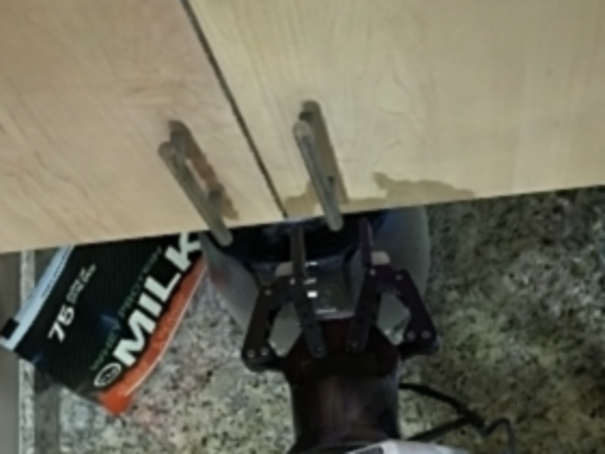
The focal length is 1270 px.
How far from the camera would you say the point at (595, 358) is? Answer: 1.598 m.
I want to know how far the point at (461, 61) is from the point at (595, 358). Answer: 0.868 m.
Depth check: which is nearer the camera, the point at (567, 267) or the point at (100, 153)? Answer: The point at (100, 153).
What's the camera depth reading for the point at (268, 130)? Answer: 0.894 m.
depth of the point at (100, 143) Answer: 0.888 m.
